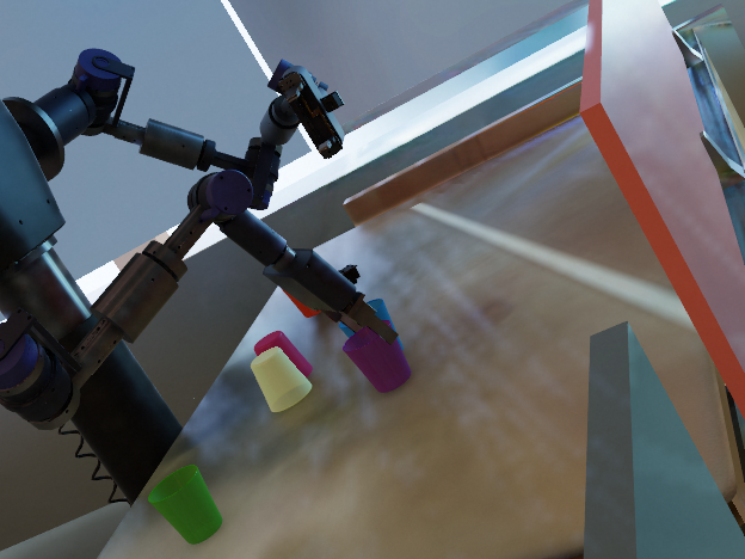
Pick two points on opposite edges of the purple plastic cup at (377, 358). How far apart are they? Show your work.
Actual size ~ 6.8 cm
Edges: (362, 372), (398, 341)
Size in pixels = sqrt((398 - 362)**2 + (372 - 341)**2) = 48 px
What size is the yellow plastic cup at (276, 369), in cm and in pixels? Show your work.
Actual size ~ 10.2 cm
Edges: (267, 350), (294, 404)
Size in pixels = sqrt((294 - 267)**2 + (404 - 350)**2) = 60 px
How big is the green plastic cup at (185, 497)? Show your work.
Actual size ~ 10.7 cm
Edges: (165, 476), (217, 530)
Size in pixels = sqrt((217 - 165)**2 + (530 - 476)**2) = 75 px
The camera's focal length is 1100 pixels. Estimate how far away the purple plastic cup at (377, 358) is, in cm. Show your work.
Depth = focal length * actual size / size in pixels = 1100 * 6.8 / 48 = 155.8 cm
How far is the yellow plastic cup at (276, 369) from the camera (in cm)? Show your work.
Depth = focal length * actual size / size in pixels = 1100 * 10.2 / 60 = 187.0 cm
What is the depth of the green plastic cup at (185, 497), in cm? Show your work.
Depth = focal length * actual size / size in pixels = 1100 * 10.7 / 75 = 156.9 cm
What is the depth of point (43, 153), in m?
2.085
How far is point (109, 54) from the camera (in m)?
2.233
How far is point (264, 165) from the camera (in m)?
2.336
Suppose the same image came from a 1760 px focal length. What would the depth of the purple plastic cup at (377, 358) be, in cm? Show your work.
Depth = focal length * actual size / size in pixels = 1760 * 6.8 / 48 = 249.3 cm
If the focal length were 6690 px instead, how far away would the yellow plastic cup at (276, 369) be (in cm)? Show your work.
Depth = focal length * actual size / size in pixels = 6690 * 10.2 / 60 = 1137.3 cm
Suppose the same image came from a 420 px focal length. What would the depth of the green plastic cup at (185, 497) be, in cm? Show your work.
Depth = focal length * actual size / size in pixels = 420 * 10.7 / 75 = 59.9 cm
